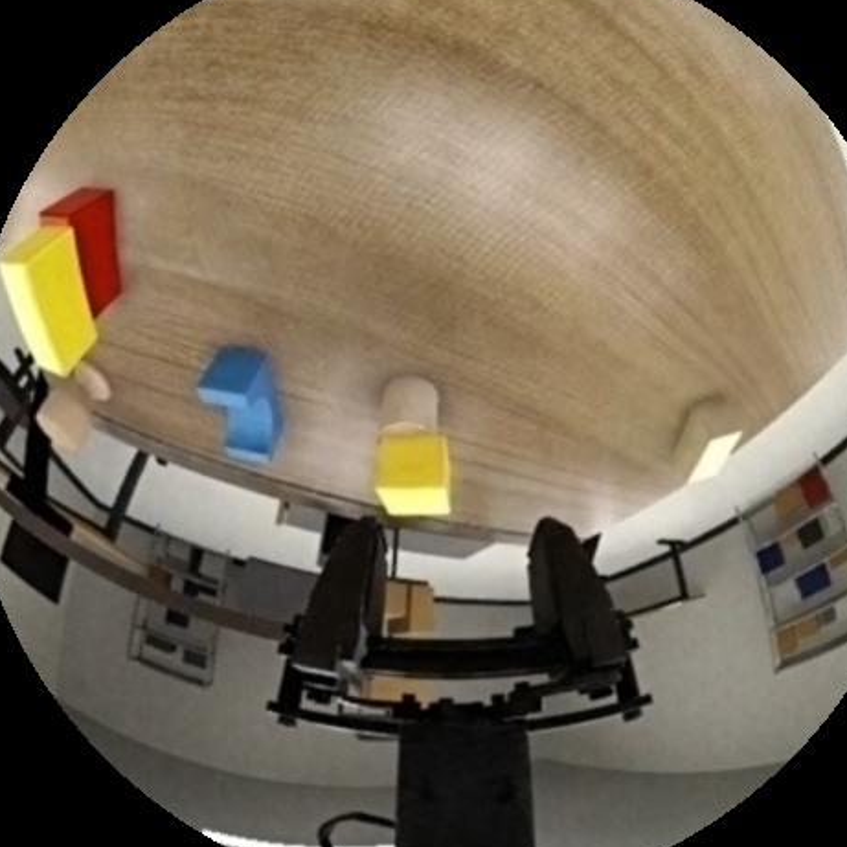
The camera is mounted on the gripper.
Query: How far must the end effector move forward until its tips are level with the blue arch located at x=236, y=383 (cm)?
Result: It's 5.4 centimeters.
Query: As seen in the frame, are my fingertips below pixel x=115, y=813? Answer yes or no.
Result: No.
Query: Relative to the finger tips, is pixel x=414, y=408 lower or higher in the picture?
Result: In the picture, pixel x=414, y=408 appears higher than the finger tips.
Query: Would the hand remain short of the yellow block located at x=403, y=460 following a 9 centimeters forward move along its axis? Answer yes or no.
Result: no
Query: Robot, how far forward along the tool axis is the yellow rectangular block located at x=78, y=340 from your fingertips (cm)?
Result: Estimated 1.9 centimeters.
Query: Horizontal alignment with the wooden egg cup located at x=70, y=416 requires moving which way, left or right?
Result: I'm going with left.
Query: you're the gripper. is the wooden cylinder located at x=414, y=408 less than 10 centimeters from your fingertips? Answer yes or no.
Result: yes
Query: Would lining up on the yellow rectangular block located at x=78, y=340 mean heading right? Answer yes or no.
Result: no
